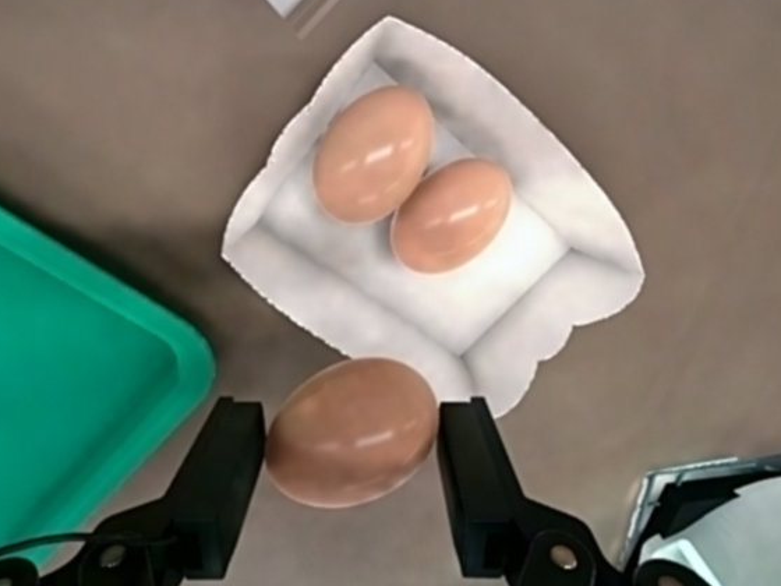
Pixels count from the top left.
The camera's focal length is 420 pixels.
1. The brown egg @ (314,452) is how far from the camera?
11.8 centimeters
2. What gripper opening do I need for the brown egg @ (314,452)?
3.9 centimeters
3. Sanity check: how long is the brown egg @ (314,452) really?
5.5 centimeters
